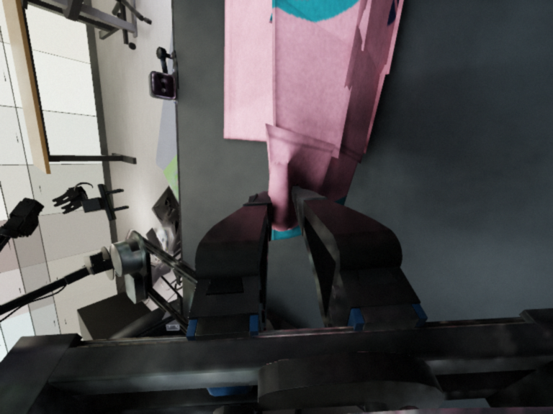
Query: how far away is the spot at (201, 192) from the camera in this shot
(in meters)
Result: about 0.508 m
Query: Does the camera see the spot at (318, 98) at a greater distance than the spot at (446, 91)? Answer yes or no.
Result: no
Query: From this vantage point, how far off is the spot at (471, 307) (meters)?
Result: about 0.235 m
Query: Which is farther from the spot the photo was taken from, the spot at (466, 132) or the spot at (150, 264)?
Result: the spot at (150, 264)
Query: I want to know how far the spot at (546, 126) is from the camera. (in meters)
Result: about 0.186 m
